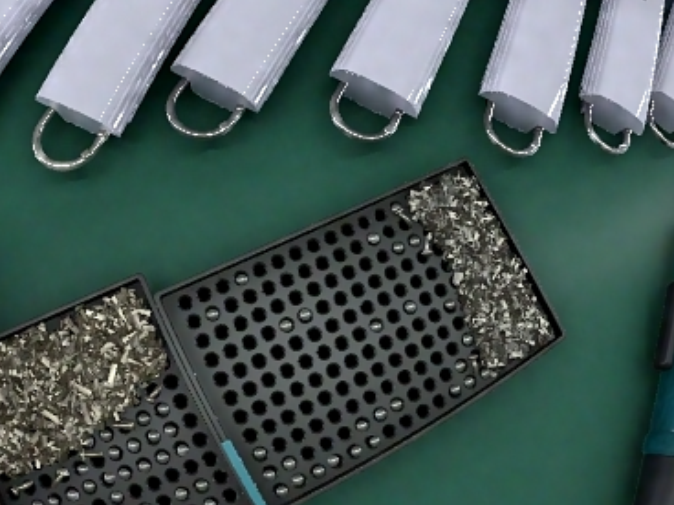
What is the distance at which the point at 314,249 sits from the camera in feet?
0.631

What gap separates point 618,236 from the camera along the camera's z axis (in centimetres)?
23.6

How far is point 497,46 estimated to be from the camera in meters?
0.227

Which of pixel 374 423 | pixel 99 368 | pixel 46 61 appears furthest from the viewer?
pixel 46 61

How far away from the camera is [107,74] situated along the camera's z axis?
0.580 feet

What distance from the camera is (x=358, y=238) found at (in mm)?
196

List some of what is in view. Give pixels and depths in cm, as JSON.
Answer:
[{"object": "black mesh tray", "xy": [328, 355], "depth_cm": 18.4}]

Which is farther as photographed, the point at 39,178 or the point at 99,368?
the point at 39,178

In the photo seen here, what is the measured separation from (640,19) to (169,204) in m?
0.261

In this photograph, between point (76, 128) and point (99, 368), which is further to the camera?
point (76, 128)

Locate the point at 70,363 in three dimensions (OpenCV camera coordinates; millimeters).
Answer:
(-88, 38, 157)

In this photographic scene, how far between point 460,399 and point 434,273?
0.161ft

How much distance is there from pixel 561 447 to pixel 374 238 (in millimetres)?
122

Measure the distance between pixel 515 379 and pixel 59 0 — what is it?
0.270 m

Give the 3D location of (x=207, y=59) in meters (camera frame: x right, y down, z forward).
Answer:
(-0.050, -0.073, 0.188)

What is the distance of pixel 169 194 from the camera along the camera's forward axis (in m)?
0.198

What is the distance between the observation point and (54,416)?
152mm

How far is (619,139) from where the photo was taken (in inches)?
9.97
